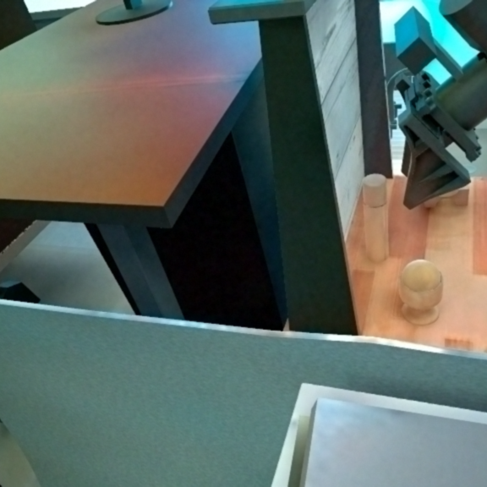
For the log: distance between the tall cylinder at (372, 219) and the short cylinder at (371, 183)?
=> Somewhere around 4.8 cm.
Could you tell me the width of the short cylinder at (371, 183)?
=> I'd say 2.9 cm.
